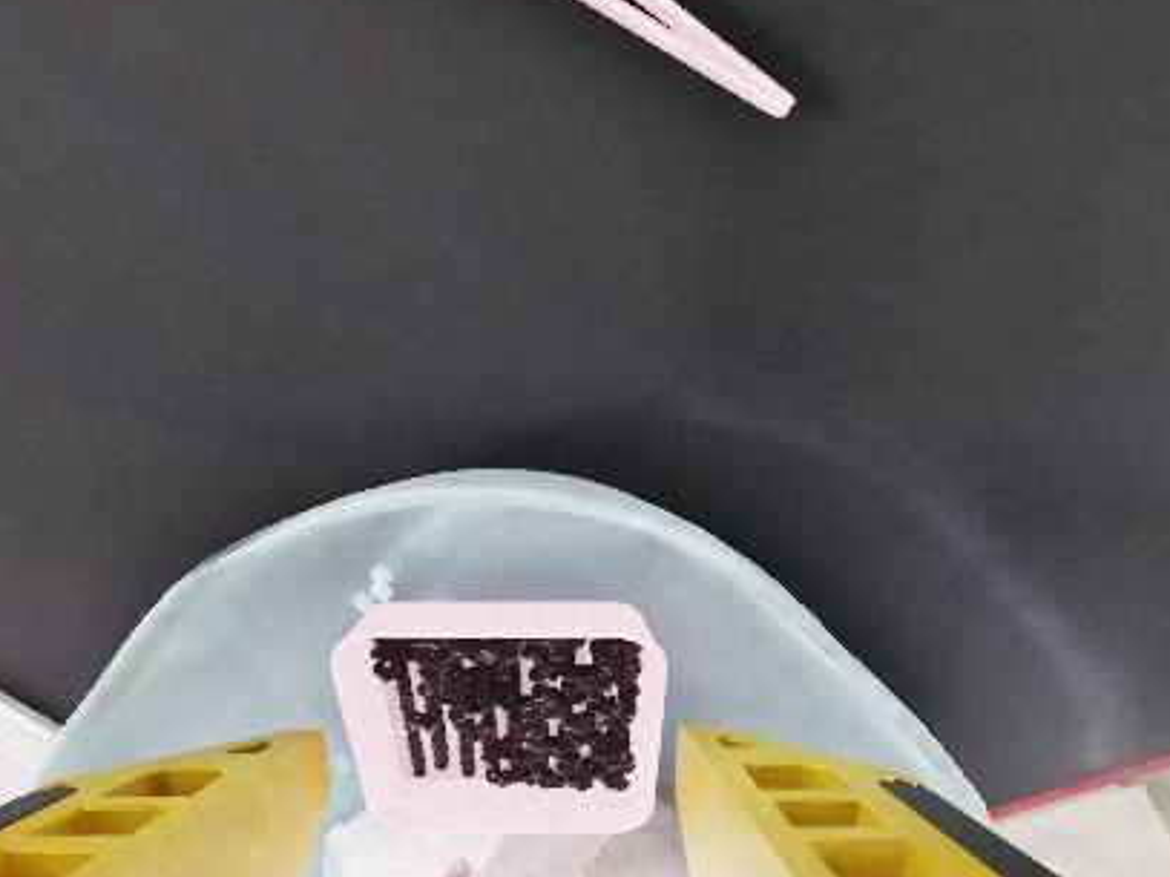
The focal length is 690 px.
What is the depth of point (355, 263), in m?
0.088
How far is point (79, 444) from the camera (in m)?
0.102
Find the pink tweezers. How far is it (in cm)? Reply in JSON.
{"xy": [697, 53], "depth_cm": 6.9}
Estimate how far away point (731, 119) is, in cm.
8.0
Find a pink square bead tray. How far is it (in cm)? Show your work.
Pixel: (363, 703)
Edge pixels: (345, 718), (661, 718)
Size in pixels = 661 - 345 = 316 px
True size ~ 5.2 cm
Distance from the camera = focal length * true size / size in pixels = 690 * 5.2 / 316 = 11.4 cm
